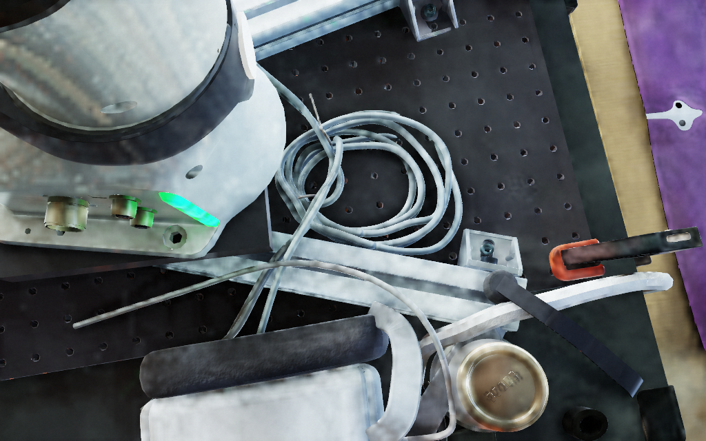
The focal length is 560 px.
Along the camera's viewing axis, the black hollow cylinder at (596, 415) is 16.4 inches out.
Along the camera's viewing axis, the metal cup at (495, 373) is 14.5 inches out.
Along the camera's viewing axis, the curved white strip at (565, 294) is 15.6 inches out.
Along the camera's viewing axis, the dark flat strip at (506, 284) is 15.3 inches out.
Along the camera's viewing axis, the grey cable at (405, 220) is 17.2 inches out.
